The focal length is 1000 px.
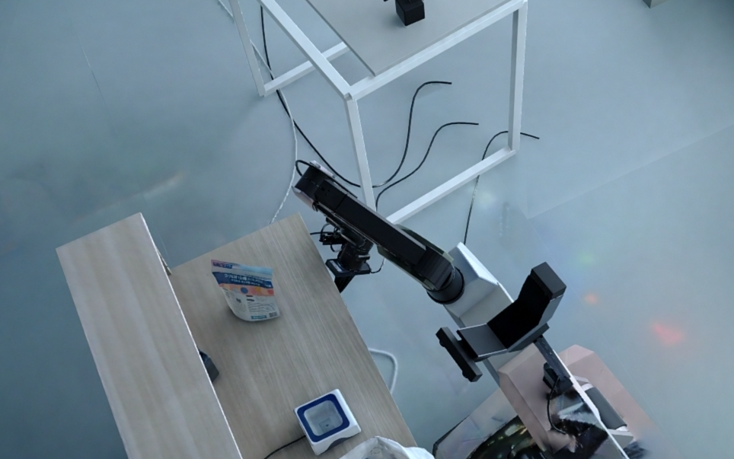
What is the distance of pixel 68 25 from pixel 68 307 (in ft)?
3.973

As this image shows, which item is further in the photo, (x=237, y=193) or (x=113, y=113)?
(x=113, y=113)

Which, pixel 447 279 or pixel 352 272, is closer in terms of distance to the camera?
pixel 447 279

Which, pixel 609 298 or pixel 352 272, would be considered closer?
pixel 352 272

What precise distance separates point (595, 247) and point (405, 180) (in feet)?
2.162

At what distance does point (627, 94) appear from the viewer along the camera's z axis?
134.04 inches

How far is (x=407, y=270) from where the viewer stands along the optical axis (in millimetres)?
2079

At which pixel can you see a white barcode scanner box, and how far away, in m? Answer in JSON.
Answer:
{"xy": [338, 425], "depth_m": 2.089}

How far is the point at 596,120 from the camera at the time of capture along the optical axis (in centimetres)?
336.3

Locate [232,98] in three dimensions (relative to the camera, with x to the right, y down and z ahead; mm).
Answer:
(-481, -469, 3566)

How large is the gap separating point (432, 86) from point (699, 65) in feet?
3.025

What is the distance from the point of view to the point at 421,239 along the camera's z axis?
209.1 cm

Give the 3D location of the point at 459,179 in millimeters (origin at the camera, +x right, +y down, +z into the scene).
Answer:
(304, -165, 3269)

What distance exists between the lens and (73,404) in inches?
119.78

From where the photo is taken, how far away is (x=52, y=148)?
11.599 ft

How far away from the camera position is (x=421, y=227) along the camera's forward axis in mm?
3226

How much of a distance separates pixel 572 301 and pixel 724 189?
634mm

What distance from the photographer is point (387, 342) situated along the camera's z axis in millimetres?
3039
